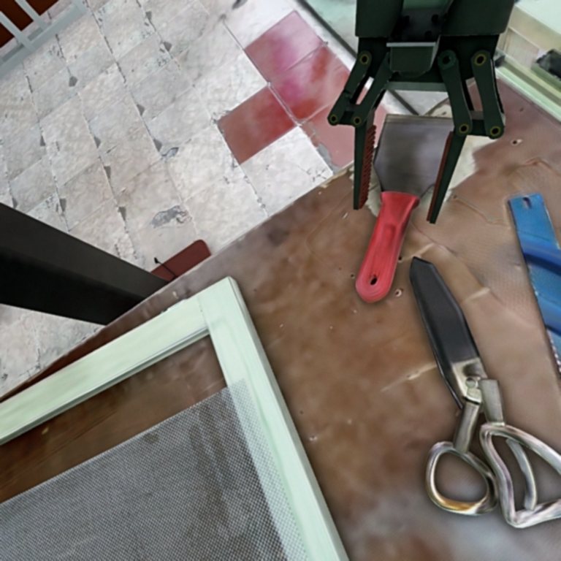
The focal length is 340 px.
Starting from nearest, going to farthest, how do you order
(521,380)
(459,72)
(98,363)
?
(459,72) → (521,380) → (98,363)

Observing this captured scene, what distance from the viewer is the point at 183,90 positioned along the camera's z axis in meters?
1.761

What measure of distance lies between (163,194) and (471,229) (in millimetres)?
1507

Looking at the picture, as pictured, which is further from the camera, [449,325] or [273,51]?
[273,51]

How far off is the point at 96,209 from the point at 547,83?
1.826m

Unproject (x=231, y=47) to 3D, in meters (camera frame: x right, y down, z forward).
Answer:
(-0.255, -1.209, 1.745)

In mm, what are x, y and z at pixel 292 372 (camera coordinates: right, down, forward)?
(12, 90, 328)

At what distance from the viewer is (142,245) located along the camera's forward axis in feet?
5.037

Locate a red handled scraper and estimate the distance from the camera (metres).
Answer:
(414, 175), 0.337 metres

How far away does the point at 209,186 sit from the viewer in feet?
4.973

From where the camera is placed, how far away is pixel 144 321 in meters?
0.399

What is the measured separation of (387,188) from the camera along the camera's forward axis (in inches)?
13.47

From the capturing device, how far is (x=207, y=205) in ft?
4.883

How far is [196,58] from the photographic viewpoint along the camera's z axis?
1.806m

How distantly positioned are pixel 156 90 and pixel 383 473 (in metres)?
2.095

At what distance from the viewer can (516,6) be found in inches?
13.99

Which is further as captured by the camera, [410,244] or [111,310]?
[111,310]

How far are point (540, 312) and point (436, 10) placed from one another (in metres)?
0.237

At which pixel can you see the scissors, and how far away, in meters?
(452, 355), 0.283 meters
